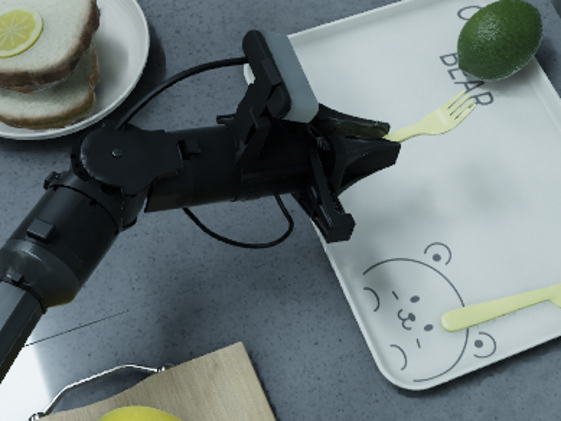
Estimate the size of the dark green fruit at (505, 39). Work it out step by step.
Real size ≈ 7.7 cm
Opposite edges: (457, 39), (541, 39)
Size in pixels = 541 − 457 = 84 px
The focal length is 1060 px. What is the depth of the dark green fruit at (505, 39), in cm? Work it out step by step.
Depth = focal length × real size ÷ size in pixels = 1060 × 7.7 ÷ 84 = 97.2 cm
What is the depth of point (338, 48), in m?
1.01
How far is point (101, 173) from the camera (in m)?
0.71
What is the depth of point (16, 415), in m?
0.83
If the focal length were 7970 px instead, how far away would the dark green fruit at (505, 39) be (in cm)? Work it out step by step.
Depth = focal length × real size ÷ size in pixels = 7970 × 7.7 ÷ 84 = 730.6 cm
